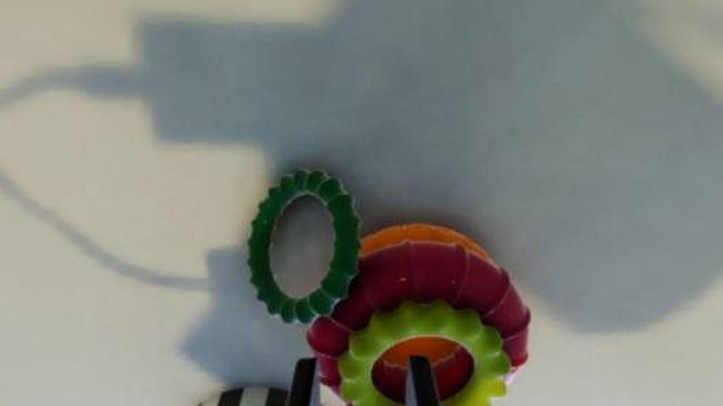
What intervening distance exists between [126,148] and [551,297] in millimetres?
223

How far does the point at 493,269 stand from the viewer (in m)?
0.13

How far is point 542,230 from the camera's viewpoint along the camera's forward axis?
0.16m

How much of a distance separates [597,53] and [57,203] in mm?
248

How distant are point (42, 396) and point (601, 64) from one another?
1.150ft

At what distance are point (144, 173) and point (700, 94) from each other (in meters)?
0.25

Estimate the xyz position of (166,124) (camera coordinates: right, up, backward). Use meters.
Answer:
(-0.084, 0.034, -0.146)

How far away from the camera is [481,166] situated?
0.15 m

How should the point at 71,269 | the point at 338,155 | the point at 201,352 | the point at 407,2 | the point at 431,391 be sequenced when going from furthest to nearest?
the point at 201,352 > the point at 71,269 > the point at 338,155 > the point at 407,2 > the point at 431,391

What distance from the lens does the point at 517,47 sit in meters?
0.14

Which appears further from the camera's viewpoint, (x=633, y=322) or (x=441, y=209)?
(x=633, y=322)

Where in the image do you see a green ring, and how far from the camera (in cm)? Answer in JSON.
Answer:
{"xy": [330, 283], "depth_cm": 11.9}

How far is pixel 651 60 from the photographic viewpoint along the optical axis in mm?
137

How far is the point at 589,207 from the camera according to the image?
160 mm

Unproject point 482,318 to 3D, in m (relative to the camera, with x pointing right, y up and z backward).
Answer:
(0.047, -0.045, -0.128)

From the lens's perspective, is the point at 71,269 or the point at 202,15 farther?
the point at 71,269

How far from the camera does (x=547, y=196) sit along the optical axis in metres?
0.16

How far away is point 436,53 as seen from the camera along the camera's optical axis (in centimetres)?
13.6
